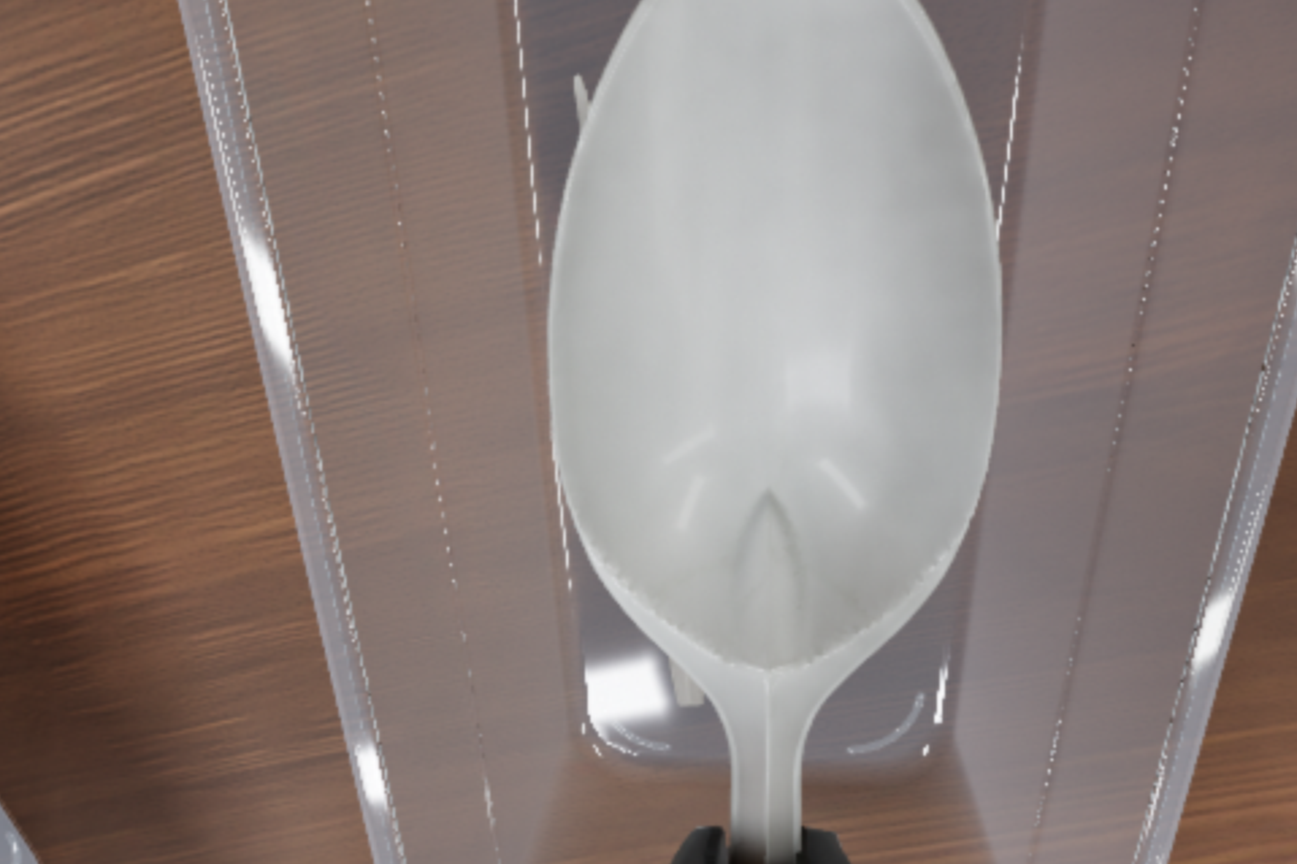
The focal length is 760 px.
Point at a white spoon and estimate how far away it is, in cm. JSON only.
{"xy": [783, 134], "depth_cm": 5.6}
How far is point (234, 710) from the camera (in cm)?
24.0
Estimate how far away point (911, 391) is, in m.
0.066
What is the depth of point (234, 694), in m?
0.238
